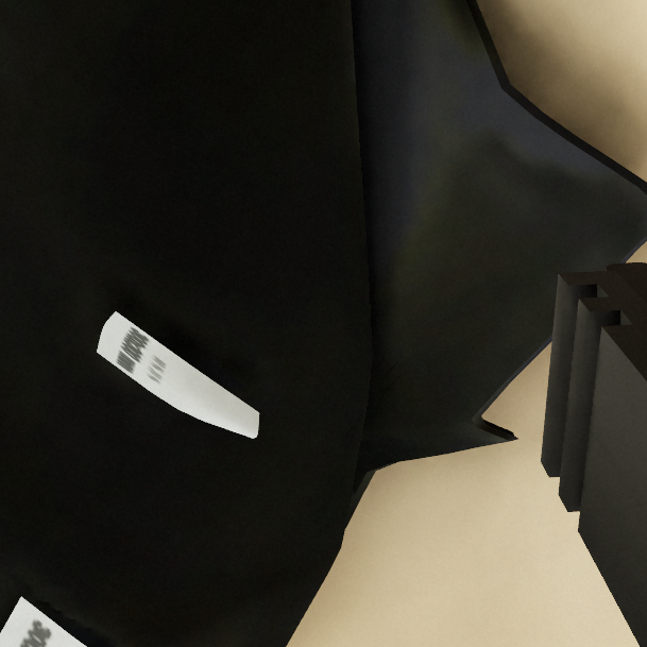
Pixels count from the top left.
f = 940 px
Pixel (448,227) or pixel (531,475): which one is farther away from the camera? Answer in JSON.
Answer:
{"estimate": "pixel (531,475)"}
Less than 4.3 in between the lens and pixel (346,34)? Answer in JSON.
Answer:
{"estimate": false}
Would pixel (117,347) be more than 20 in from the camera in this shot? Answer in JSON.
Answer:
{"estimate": false}
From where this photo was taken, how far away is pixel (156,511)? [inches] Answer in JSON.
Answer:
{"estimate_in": 8.0}
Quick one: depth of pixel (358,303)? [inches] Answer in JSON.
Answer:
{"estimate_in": 7.7}
